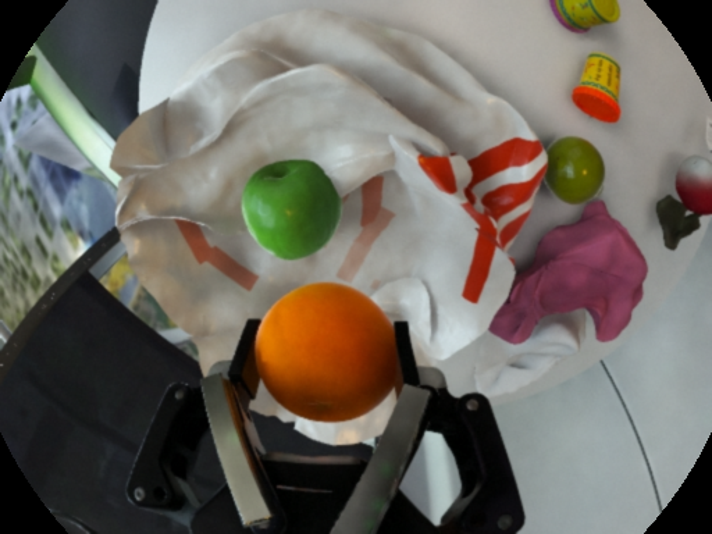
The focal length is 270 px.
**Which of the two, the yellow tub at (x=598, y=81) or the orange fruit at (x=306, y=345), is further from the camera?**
The yellow tub.

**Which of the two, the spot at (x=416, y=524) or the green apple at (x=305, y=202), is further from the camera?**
The green apple at (x=305, y=202).

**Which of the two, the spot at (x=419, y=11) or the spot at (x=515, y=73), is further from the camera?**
The spot at (x=515, y=73).

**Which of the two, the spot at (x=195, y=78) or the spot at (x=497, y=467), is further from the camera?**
The spot at (x=195, y=78).

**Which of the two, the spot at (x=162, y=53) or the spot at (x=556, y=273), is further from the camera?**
The spot at (x=556, y=273).

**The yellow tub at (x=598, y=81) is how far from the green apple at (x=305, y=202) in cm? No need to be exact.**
27 centimeters.

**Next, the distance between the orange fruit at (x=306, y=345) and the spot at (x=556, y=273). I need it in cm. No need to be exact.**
29 centimeters.

